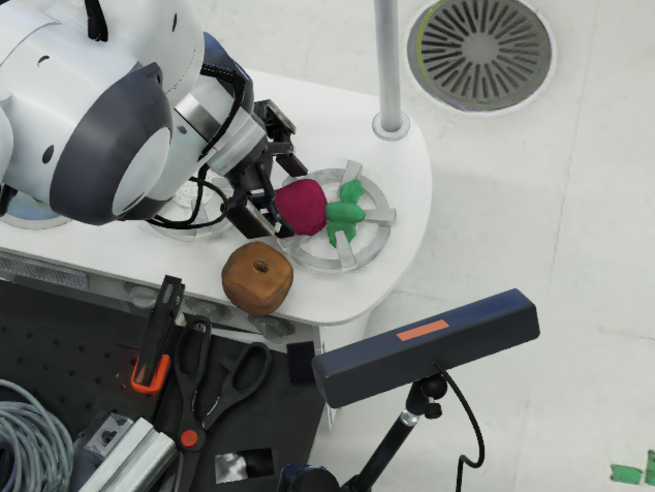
- the brown plush toy at (262,281) depth (from camera): 1.60 m
- lens-to-pink plush beet at (311,207) distance: 1.64 m
- depth reading for pixel (228,274): 1.61 m
- measured depth of pixel (169,6): 1.05 m
